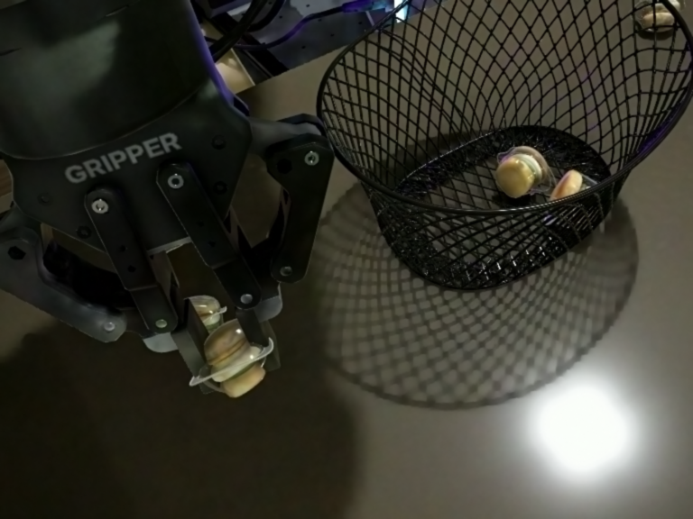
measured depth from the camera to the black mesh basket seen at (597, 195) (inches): 13.0
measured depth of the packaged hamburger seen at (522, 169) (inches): 16.1
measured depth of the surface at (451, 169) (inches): 17.7
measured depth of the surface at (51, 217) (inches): 9.1
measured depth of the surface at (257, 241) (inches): 17.6
